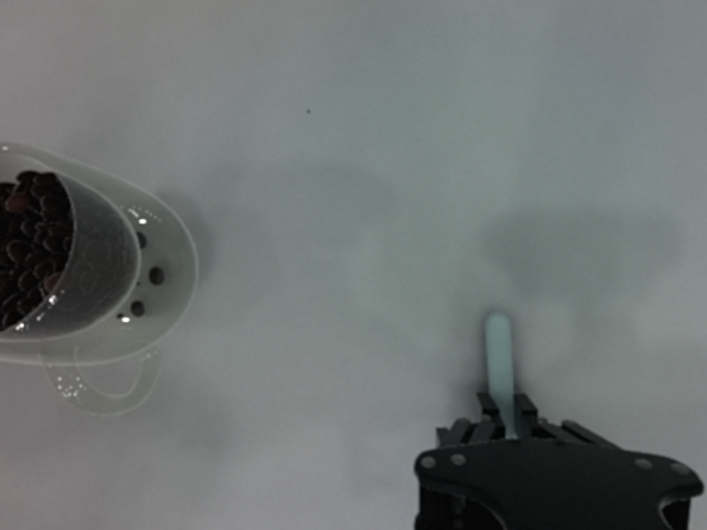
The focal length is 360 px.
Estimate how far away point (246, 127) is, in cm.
22.5
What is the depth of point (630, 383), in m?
0.19
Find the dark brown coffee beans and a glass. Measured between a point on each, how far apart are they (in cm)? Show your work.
Dark brown coffee beans: at (31, 266), depth ≈ 15.2 cm
Glass: at (108, 301), depth ≈ 14.7 cm
Difference in the image plane ≈ 3.9 cm
Depth difference = 15.2 - 14.7 = 0.5 cm
Straight-line distance = sqrt(difference in the image plane^2 + depth difference^2) = sqrt(3.9^2 + 0.5^2) = 3.9 cm
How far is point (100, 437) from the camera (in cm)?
19.8
